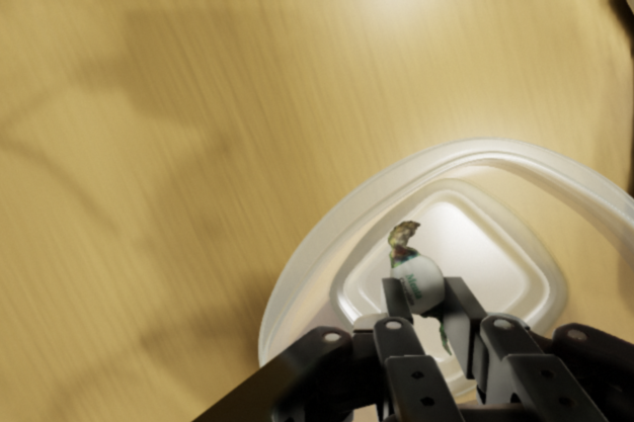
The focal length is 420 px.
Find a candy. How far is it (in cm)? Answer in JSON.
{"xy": [419, 296], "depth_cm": 16.1}
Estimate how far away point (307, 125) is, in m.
0.181
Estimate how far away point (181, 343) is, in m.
0.208
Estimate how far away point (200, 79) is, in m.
0.182
